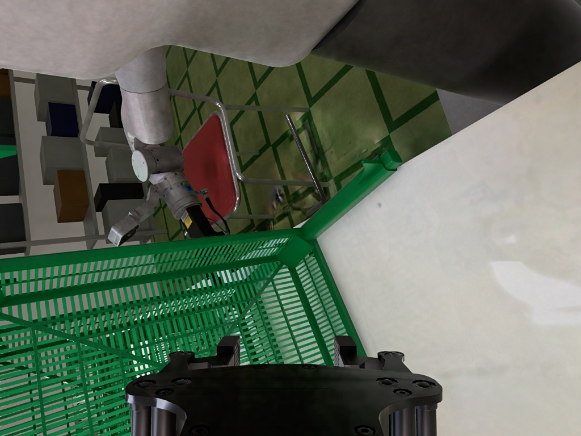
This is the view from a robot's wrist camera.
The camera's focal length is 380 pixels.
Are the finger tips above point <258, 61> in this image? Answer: No.
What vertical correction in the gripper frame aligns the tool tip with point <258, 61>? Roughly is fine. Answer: Go 22 centimeters up.
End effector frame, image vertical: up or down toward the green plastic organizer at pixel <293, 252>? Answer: It's up.
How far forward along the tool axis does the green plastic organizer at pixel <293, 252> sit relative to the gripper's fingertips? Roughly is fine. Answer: Estimated 37 centimeters.
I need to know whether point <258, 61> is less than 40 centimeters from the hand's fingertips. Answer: Yes
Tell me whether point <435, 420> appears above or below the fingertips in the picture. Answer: In the picture, point <435, 420> is below the fingertips.
